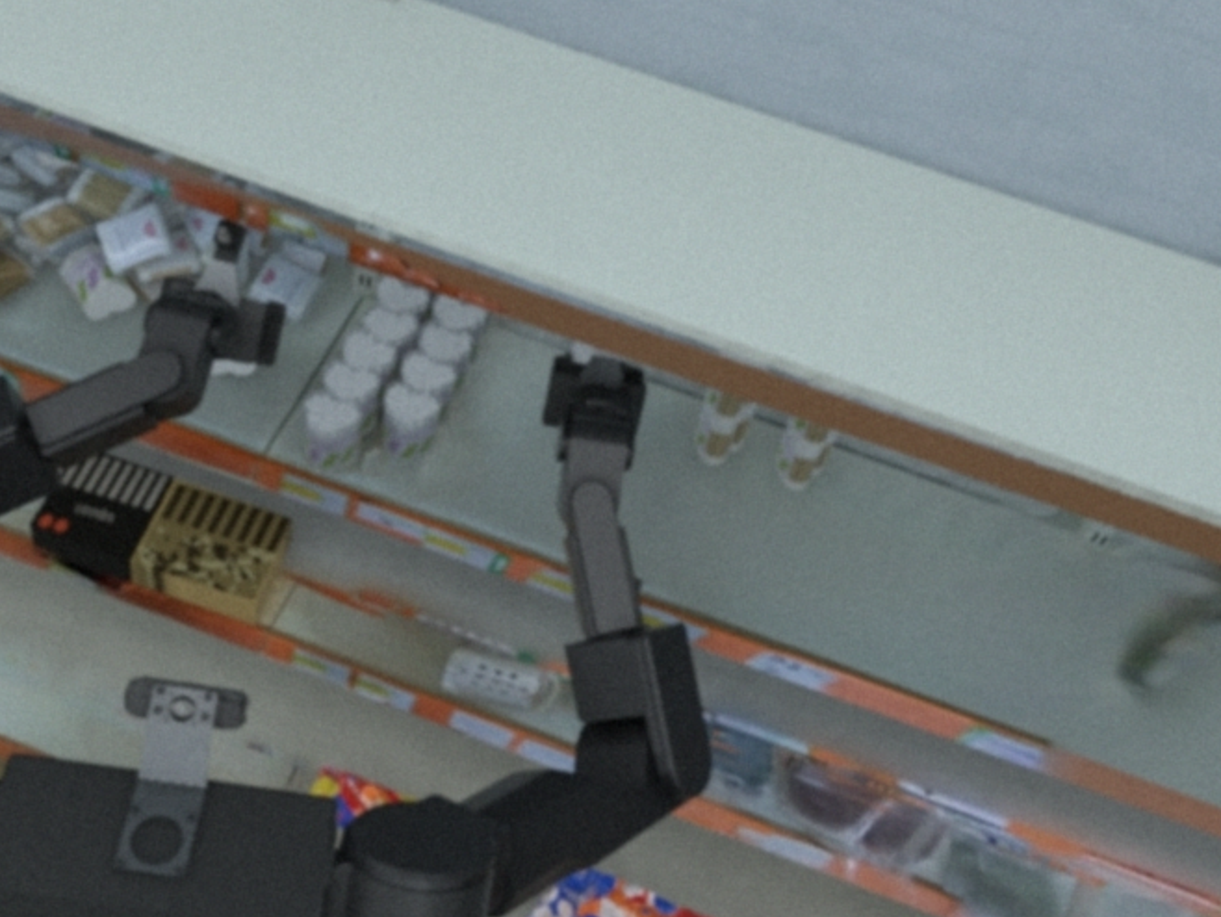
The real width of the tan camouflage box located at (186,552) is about 0.18 m.
